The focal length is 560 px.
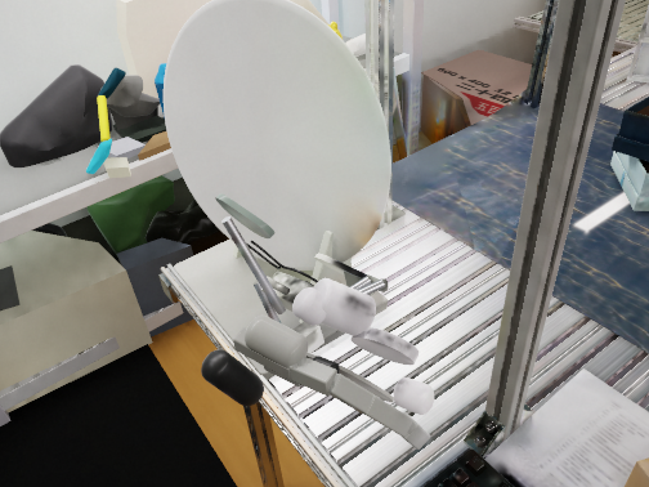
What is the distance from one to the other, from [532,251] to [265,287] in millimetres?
241

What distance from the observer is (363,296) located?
1.687ft

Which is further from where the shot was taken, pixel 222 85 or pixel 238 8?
pixel 222 85

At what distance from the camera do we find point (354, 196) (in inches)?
27.50

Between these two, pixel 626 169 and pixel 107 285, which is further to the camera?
pixel 107 285

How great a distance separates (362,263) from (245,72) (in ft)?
1.24

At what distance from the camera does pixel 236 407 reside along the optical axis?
62.92 inches

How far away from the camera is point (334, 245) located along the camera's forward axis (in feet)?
2.48

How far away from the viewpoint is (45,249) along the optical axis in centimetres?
171.3

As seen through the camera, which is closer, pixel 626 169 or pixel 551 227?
pixel 551 227

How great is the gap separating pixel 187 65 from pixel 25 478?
127.5 centimetres

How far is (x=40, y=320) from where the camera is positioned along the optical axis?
1.52m

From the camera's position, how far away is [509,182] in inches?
42.79

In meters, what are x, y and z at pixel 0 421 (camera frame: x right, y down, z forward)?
(-0.948, 0.522, 1.569)

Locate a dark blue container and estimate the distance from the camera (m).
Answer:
(647,151), 0.955 m

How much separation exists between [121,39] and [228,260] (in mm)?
1142

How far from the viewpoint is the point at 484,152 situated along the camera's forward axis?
1.18m

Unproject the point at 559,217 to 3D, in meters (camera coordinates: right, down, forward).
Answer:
(0.189, -0.022, 0.466)
